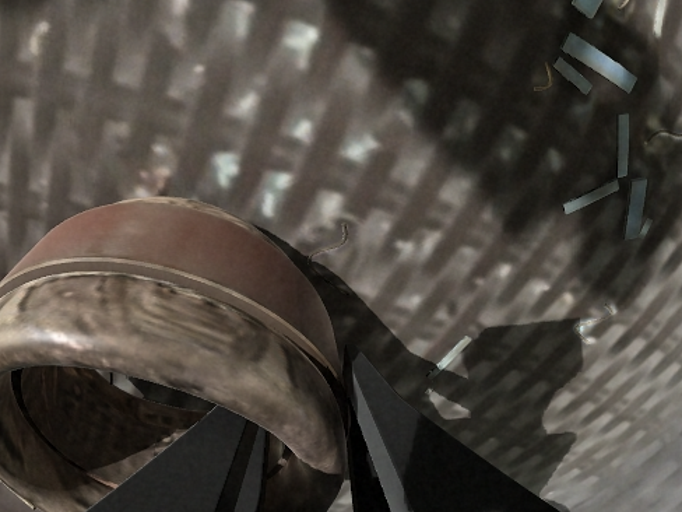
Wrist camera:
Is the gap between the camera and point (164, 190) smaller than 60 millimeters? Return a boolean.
False
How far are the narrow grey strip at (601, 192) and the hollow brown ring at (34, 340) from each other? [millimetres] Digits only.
151
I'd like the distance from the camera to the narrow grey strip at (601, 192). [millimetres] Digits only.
112
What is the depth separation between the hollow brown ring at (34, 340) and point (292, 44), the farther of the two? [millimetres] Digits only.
41
